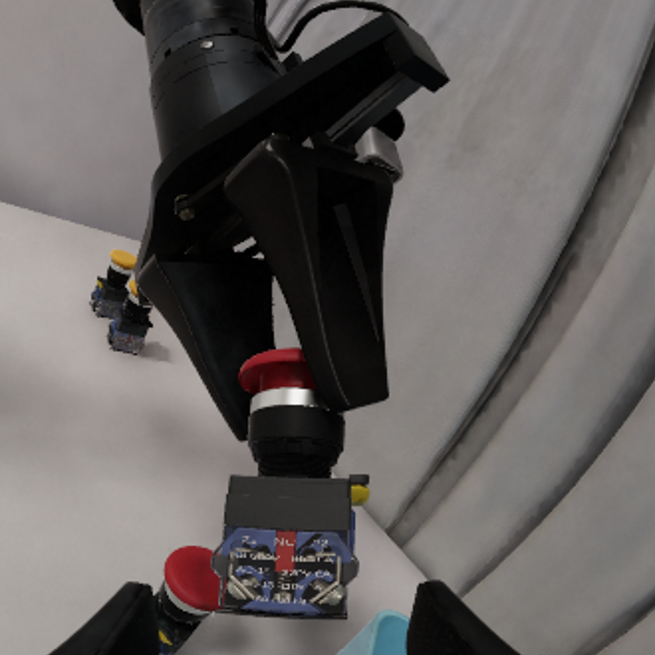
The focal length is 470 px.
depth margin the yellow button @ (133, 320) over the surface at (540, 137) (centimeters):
9
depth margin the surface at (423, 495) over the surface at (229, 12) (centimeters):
27
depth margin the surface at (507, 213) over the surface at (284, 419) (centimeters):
26
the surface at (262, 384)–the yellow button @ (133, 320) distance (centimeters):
37
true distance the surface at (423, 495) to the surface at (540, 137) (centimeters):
35
